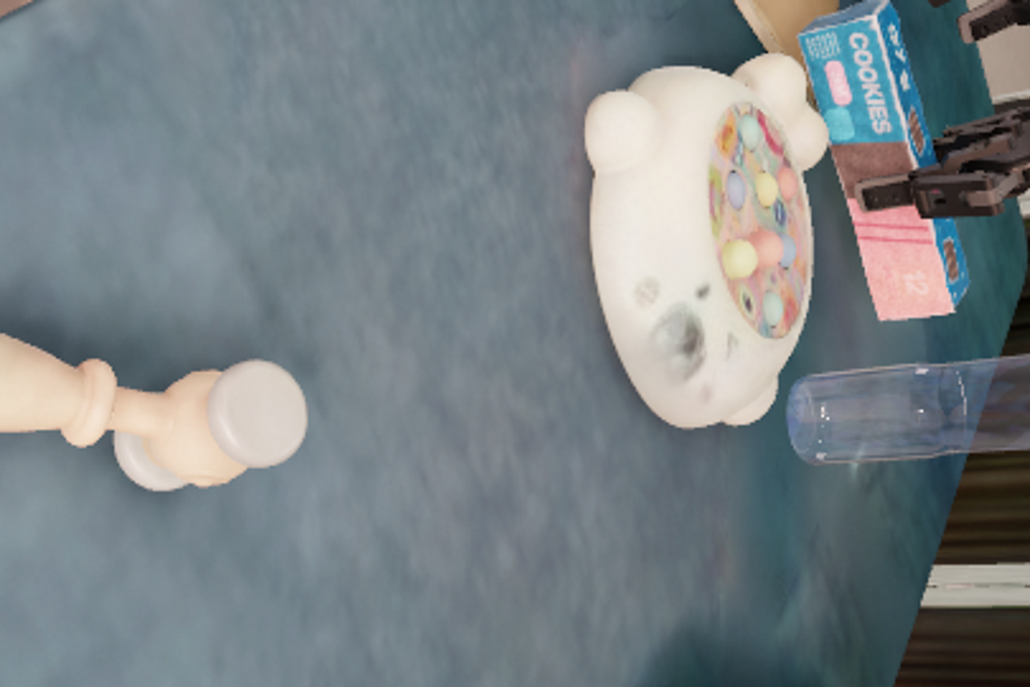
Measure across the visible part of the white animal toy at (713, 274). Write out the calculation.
Real size ~ 20.3 cm
Edges: (703, 68), (721, 419)
Size in pixels = sqrt((721 - 703)**2 + (419 - 68)**2) = 351 px
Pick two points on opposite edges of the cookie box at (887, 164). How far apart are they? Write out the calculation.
Real size ~ 21.5 cm
Edges: (843, 10), (930, 314)
Size in pixels = sqrt((930 - 843)**2 + (314 - 10)**2) = 316 px
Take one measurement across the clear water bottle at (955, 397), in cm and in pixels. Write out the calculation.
Real size ~ 5.7 cm
Edges: (952, 364), (960, 452)
Size in pixels = sqrt((960 - 952)**2 + (452 - 364)**2) = 88 px
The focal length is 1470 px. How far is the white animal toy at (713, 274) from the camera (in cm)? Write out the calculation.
Distance from the camera = focal length * real size / size in pixels = 1470 * 20.3 / 351 = 85.0 cm
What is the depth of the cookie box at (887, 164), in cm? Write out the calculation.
Distance from the camera = focal length * real size / size in pixels = 1470 * 21.5 / 316 = 100.0 cm
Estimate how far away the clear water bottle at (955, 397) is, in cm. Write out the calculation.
Distance from the camera = focal length * real size / size in pixels = 1470 * 5.7 / 88 = 95.2 cm
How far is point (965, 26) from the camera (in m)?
1.048
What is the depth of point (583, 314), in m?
0.782
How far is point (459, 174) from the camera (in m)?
0.697
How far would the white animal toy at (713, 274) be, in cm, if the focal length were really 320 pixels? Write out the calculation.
Distance from the camera = focal length * real size / size in pixels = 320 * 20.3 / 351 = 18.5 cm
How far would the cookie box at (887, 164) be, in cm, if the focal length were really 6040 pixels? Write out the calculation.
Distance from the camera = focal length * real size / size in pixels = 6040 * 21.5 / 316 = 410.9 cm
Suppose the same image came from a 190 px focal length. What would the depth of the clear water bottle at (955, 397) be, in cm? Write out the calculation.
Distance from the camera = focal length * real size / size in pixels = 190 * 5.7 / 88 = 12.3 cm
